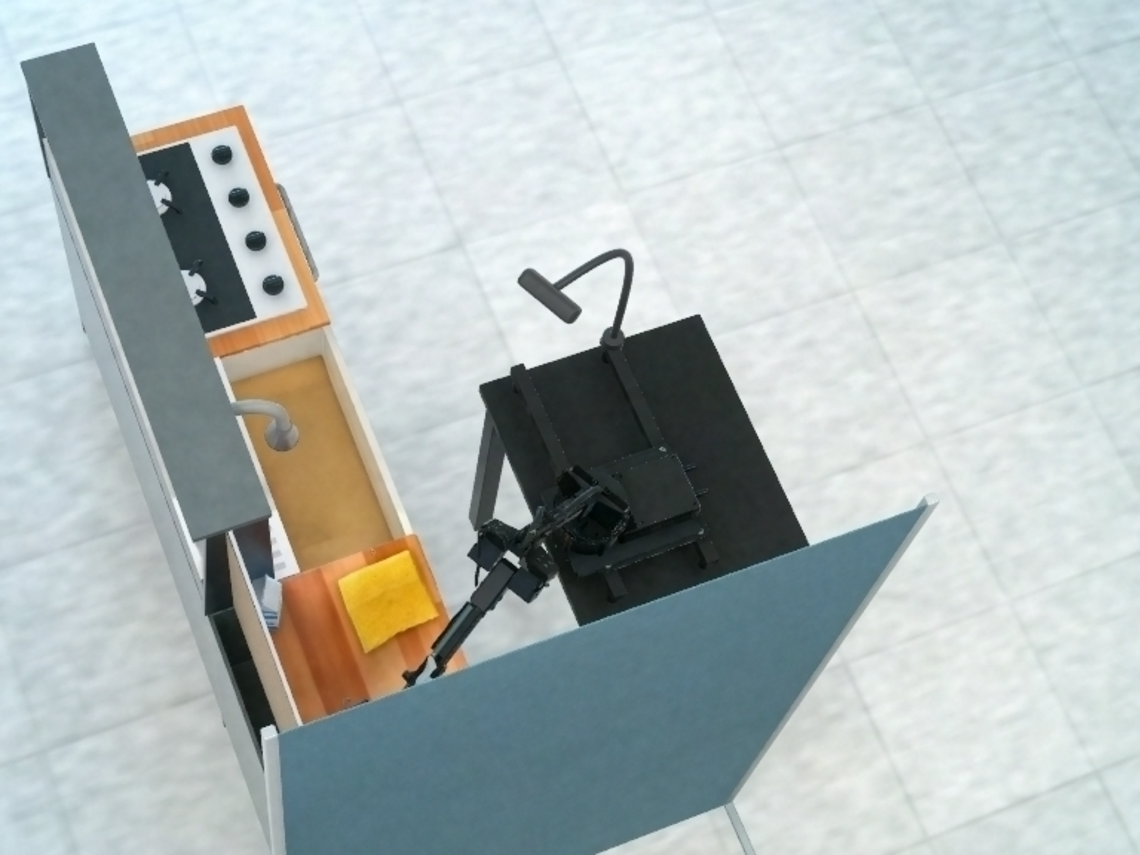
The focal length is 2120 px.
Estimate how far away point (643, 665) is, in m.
2.352
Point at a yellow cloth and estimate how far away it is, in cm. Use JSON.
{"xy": [385, 613], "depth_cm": 285.0}
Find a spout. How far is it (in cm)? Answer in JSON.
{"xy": [276, 434], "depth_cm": 278.8}
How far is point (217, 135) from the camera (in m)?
3.127
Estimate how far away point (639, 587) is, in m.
2.940
